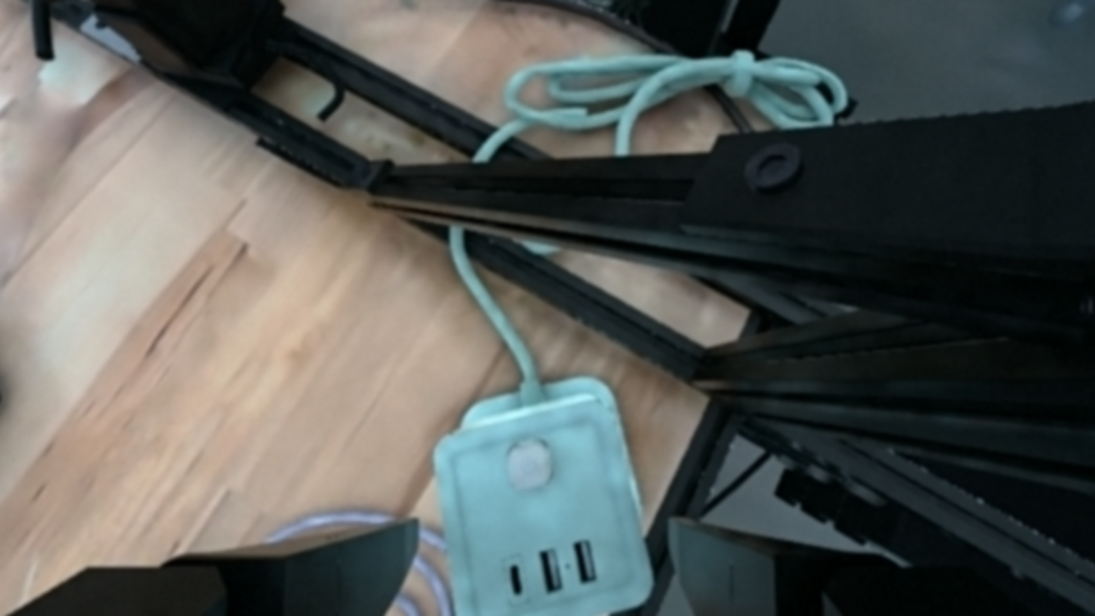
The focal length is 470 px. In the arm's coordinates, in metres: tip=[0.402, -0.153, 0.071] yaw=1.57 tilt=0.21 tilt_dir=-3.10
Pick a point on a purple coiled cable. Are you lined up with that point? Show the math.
Purple coiled cable: at (307, 521)
Going straight down, the gripper lands at: (552, 480)
Gap right in the image ≈ -0.122 m
Gap up in the image ≈ -0.018 m
Image right, in the arm's axes = (cos(yaw), sin(yaw)) = (cos(1.57), sin(1.57)) = (0.001, 1.000)
Image up, in the arm's axes = (-sin(yaw), cos(yaw)) = (-1.000, 0.001)
Move = gap right * image right + gap up * image up = -0.122 * (0.001, 1.000) + (-0.018) * (-1.000, 0.001) = (0.018, -0.122) m
Target = tip + move = (0.402, -0.153) + (0.018, -0.122) = (0.420, -0.275) m
Distance to move = sqrt(0.018^2 + (-0.122)^2) = 0.123 m
Lined up (within 0.02 m)? 0.123 >= 0.02, so no
